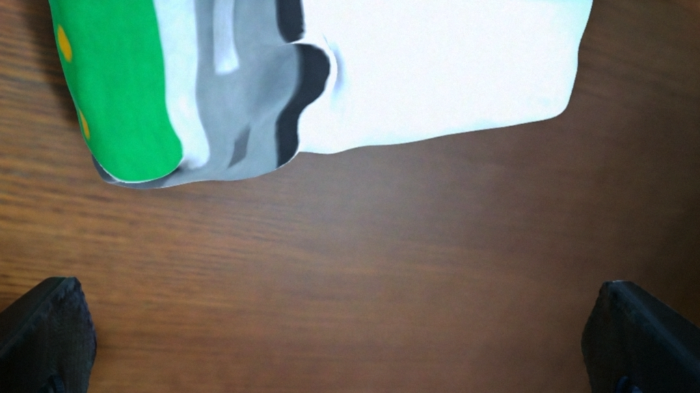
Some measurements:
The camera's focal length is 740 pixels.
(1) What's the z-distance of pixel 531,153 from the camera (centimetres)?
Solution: Looks like 27.0 cm.
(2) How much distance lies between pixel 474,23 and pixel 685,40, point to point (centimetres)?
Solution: approx 12.7 cm
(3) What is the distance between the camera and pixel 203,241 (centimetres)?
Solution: 23.6 cm or so.
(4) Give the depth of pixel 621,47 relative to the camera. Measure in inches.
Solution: Maybe 10.1 in.
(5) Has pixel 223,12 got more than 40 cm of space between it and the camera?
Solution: Nope.
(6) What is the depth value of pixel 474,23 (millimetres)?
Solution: About 179 mm from the camera.
